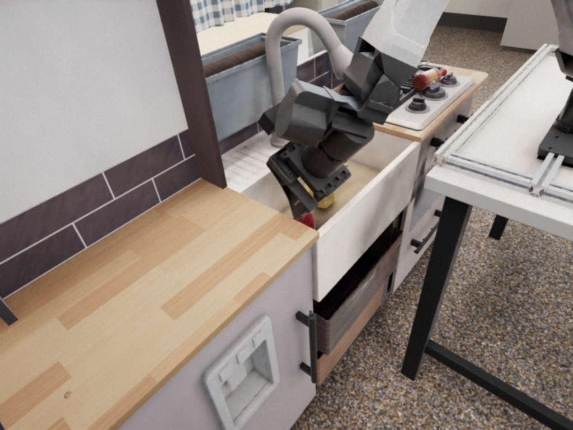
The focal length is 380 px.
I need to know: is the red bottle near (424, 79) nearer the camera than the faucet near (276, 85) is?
no
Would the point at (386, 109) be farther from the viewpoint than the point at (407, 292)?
no
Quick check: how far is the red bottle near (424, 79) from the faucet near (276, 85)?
0.346 m
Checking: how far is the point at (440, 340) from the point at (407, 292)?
0.162 m
